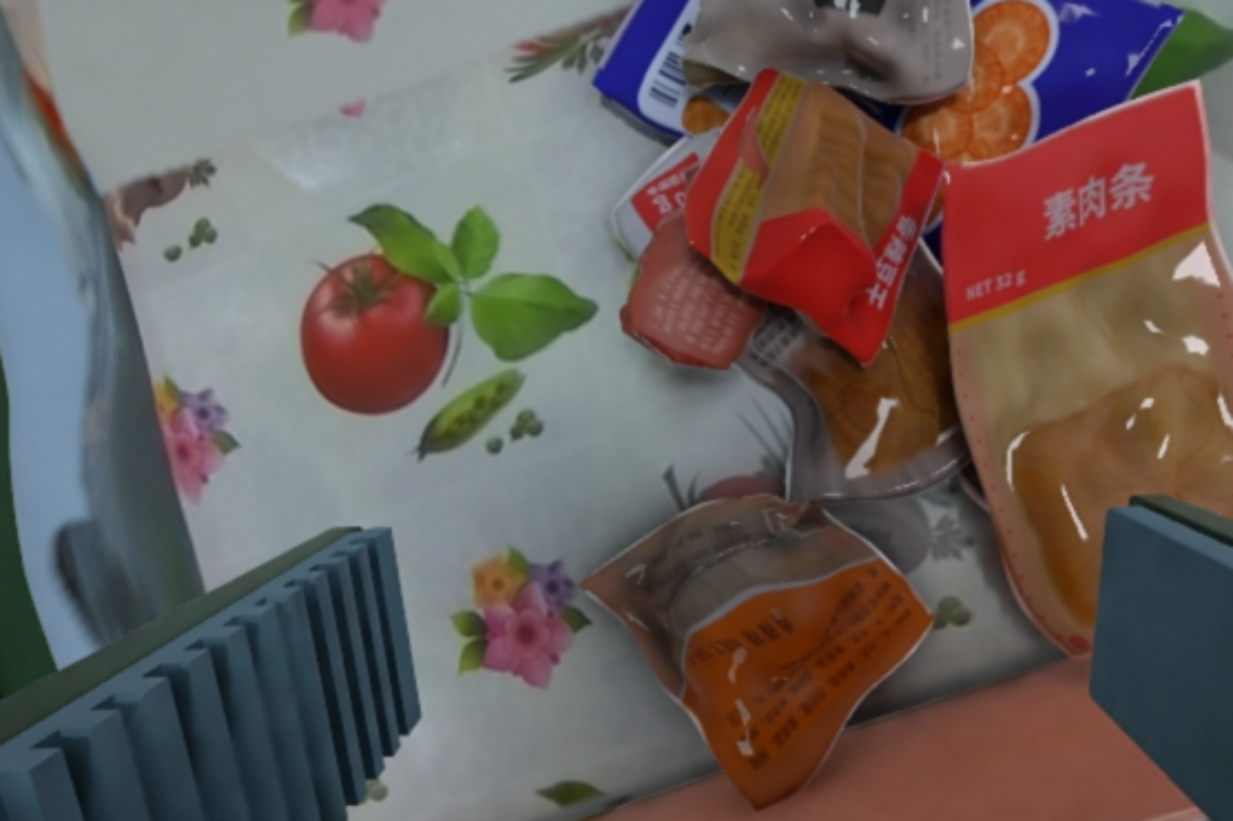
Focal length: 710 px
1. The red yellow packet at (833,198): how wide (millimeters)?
71 millimeters
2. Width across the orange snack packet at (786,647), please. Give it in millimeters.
88 millimeters
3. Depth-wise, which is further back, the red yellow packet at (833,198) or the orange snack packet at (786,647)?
the orange snack packet
